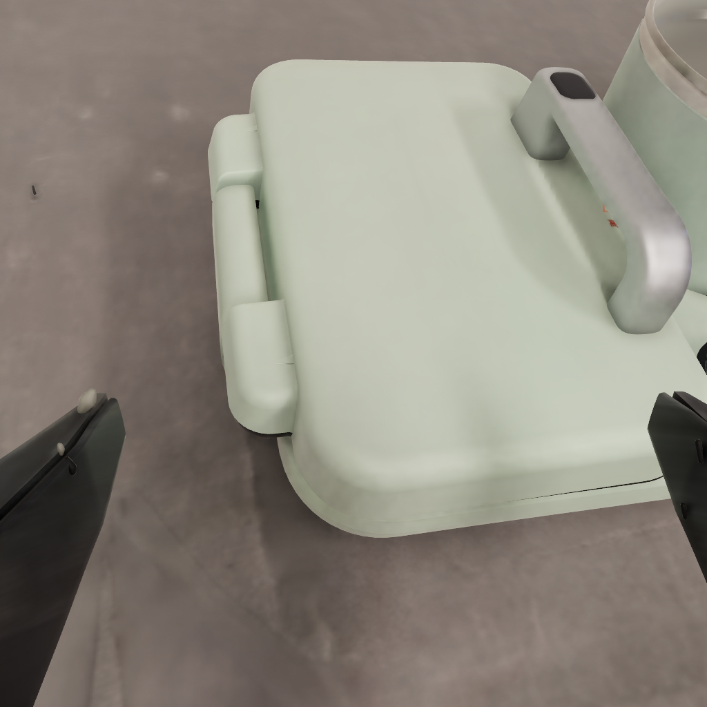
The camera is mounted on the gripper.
the green breakfast machine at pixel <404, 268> along-axis offset from fingertips	15.0 cm
the spot at pixel <328, 576> ahead of fingertips along the approach axis	8.5 cm
depth of the spot at pixel <422, 244>	26.5 cm
